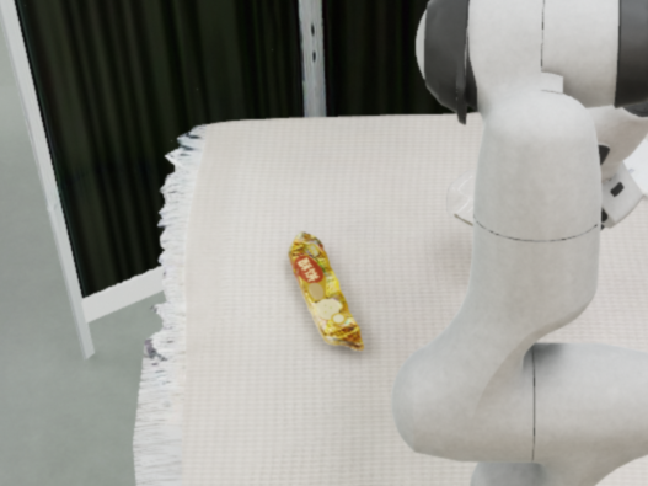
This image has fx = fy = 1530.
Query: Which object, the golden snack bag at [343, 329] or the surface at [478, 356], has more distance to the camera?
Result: the golden snack bag at [343, 329]
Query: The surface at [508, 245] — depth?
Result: 1.29m
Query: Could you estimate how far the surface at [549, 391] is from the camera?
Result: 1.36m
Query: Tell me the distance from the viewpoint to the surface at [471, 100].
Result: 1.31m
